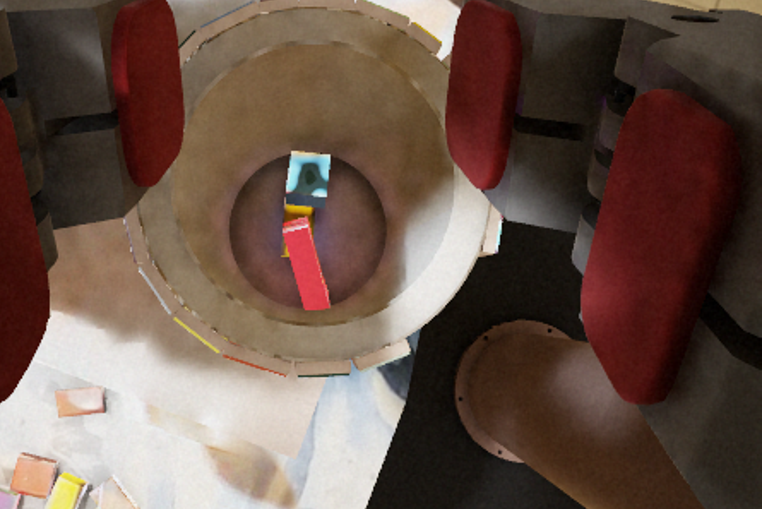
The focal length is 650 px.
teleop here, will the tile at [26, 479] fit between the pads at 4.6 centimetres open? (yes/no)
Yes
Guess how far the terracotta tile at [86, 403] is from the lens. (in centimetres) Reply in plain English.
The range from the camera to the terracotta tile at [86, 403] is 30.7 centimetres.
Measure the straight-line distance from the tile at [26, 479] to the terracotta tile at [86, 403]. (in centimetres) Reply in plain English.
Between the tile at [26, 479] and the terracotta tile at [86, 403], the distance is 4.4 centimetres.
